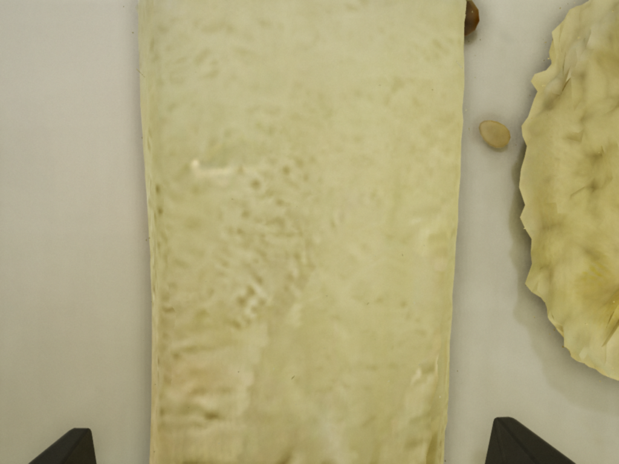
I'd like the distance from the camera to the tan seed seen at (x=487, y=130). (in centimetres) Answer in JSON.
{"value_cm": 15.5}
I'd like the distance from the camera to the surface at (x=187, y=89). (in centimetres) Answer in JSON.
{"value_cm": 11.6}
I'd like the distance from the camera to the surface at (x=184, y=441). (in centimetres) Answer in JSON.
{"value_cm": 11.6}
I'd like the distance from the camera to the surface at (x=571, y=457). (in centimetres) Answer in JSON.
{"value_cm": 15.8}
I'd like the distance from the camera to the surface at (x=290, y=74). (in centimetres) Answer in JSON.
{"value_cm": 11.2}
